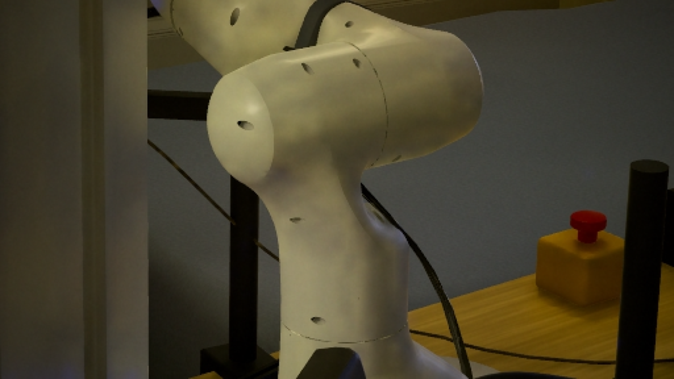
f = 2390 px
> Estimate the camera's range to pixel (502,223). Use a full sentence.
The camera is separated from pixel (502,223) by 11.2 ft.
> Work out how far pixel (502,223) is from pixel (150,344). Use a full sentence.
Measured in 3D, the distance from pixel (502,223) to pixel (150,344) is 1.7 ft.
> What is the true 3D distance from pixel (400,125) to pixel (141,19)? Use a full sentence.
In the real scene, pixel (400,125) and pixel (141,19) are separated by 1.4 ft, point to point.
